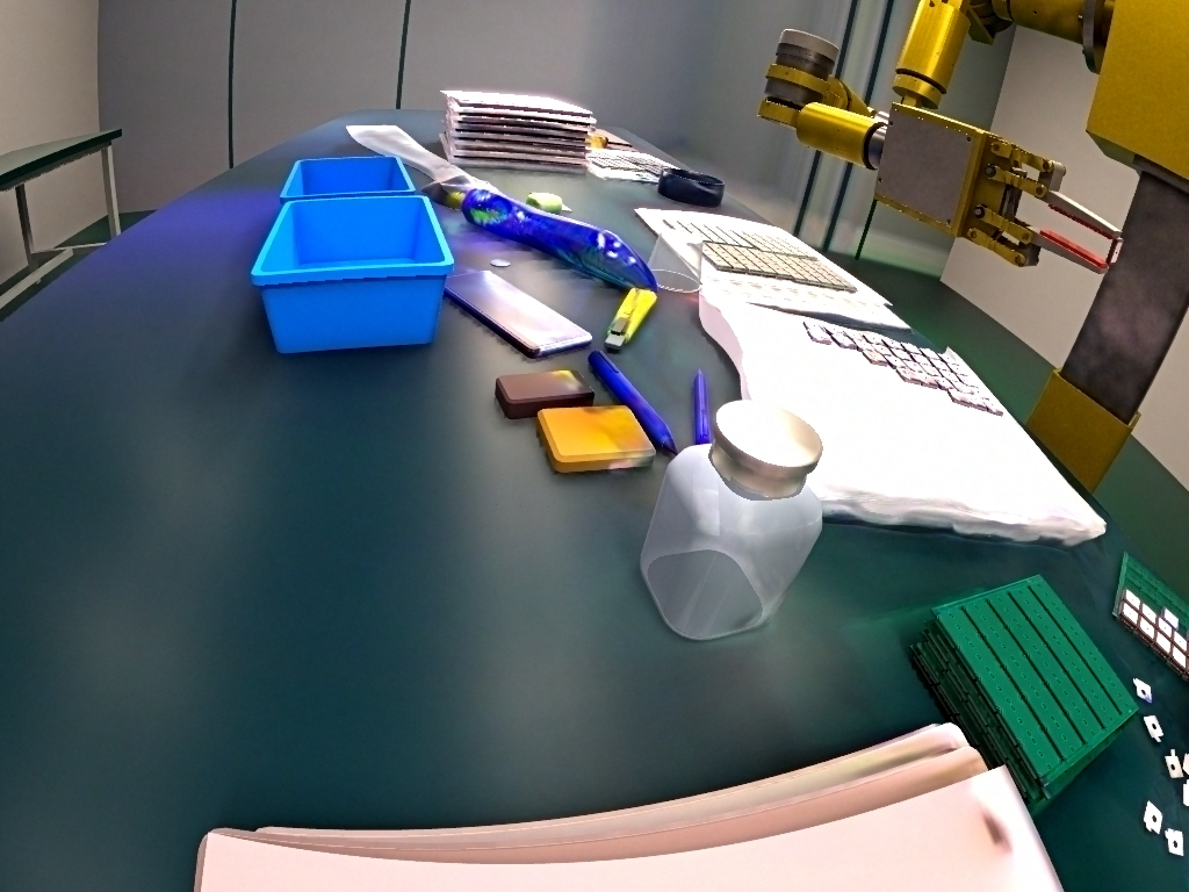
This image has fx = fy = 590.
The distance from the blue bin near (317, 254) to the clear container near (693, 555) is 56.5 centimetres.
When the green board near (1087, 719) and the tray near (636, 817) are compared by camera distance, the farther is the green board.
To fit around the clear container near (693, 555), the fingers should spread 7.7 centimetres.
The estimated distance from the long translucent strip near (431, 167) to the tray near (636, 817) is 119.4 centimetres.
